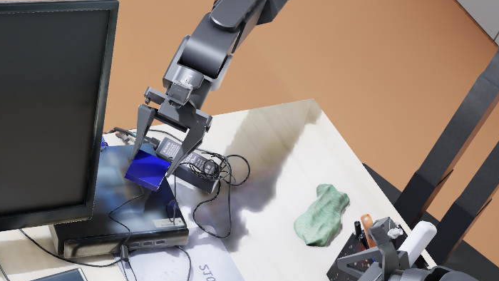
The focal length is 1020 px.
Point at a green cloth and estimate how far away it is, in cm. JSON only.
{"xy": [326, 220], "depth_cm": 161.8}
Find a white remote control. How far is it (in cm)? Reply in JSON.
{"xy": [418, 234], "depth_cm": 146.9}
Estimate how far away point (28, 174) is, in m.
1.342
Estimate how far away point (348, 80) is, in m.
3.174
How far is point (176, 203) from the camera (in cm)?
153.2
